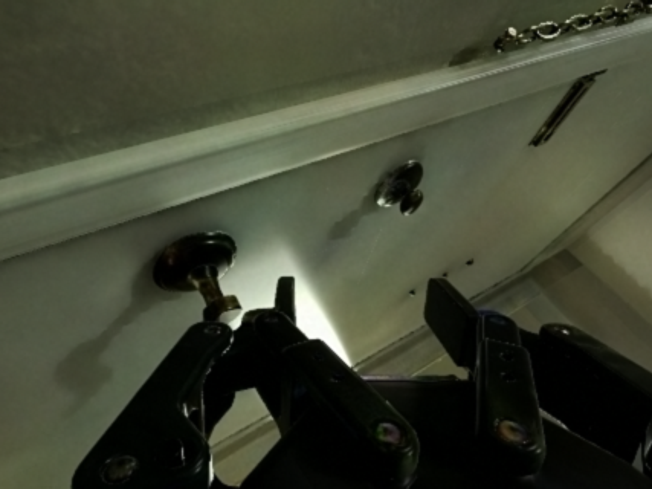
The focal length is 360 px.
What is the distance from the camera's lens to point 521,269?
55.12 inches

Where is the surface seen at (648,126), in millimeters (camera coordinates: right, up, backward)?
(602, 222, -701)

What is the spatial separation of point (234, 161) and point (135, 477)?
165 millimetres

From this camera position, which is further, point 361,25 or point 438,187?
point 438,187

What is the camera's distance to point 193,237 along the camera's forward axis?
0.817ft

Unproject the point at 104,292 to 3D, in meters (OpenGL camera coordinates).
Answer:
(-0.159, -0.034, -0.253)

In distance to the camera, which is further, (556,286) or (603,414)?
(556,286)

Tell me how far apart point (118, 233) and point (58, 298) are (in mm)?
68

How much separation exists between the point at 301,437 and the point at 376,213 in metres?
0.322

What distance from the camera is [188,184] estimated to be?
19.9 cm

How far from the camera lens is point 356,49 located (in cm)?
20.9

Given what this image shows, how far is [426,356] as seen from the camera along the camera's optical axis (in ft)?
4.175

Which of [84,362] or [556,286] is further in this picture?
[556,286]

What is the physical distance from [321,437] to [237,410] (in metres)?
0.781

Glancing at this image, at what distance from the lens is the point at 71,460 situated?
0.479 metres

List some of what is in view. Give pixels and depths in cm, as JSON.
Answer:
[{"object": "chain link", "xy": [507, 38], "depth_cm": 24.9}]

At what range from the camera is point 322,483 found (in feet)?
0.219

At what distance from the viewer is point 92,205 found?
0.175 m
